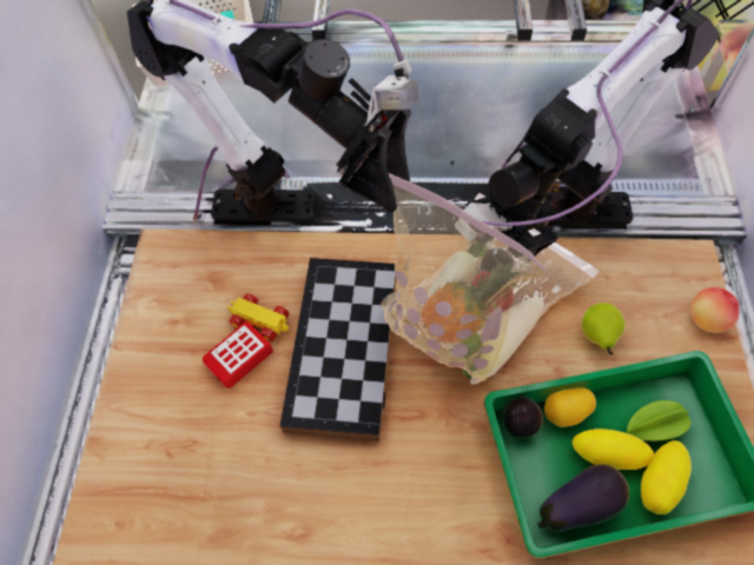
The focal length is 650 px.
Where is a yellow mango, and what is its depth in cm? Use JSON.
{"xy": [668, 460], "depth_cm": 96.8}
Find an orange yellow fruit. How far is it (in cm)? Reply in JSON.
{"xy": [570, 404], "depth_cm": 101.3}
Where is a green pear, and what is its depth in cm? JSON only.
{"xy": [601, 330], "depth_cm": 107.6}
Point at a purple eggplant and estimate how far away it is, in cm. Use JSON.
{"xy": [606, 492], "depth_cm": 92.8}
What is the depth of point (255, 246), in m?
1.25
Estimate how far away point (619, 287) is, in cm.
118.0
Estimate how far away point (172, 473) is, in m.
1.04
